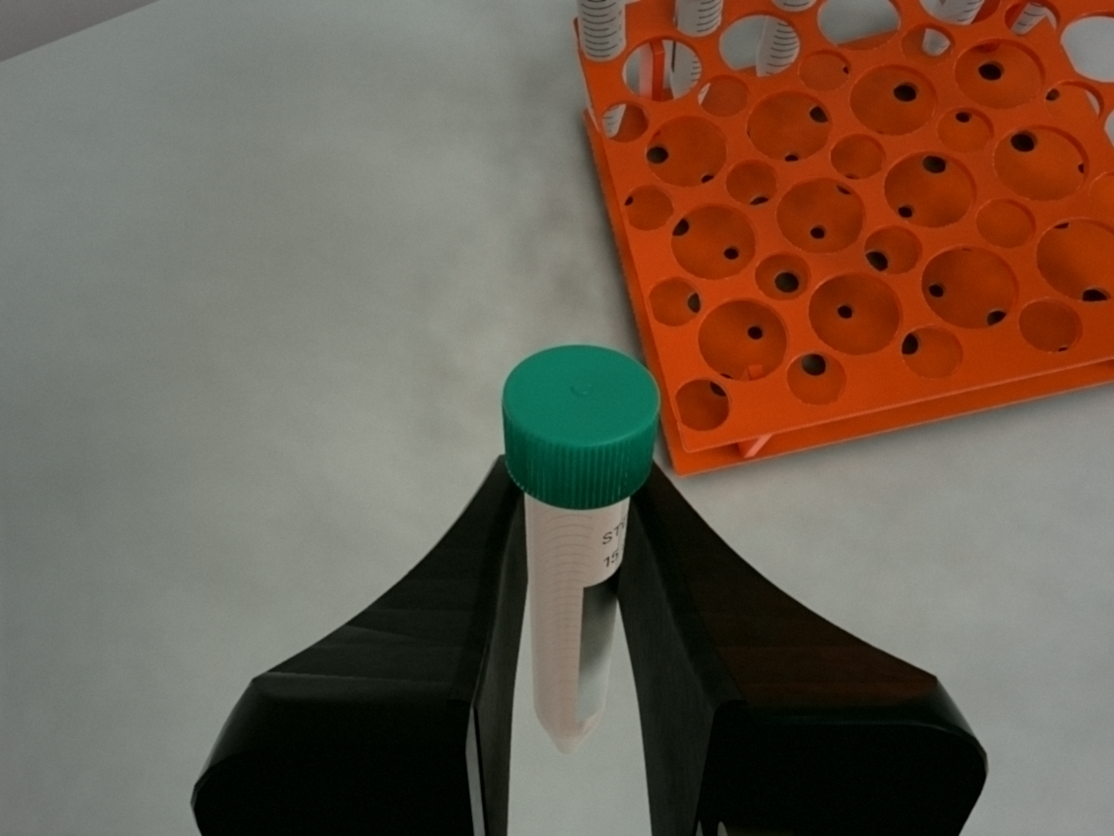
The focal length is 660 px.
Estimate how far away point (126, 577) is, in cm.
27.9
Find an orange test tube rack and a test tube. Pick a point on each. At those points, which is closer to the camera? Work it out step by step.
Orange test tube rack: pixel (1007, 198), depth ≈ 21.6 cm
Test tube: pixel (558, 581), depth ≈ 11.0 cm
Compare the depths: 11.0 < 21.6
Answer: test tube
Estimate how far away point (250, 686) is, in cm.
5.8
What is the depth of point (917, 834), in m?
0.061
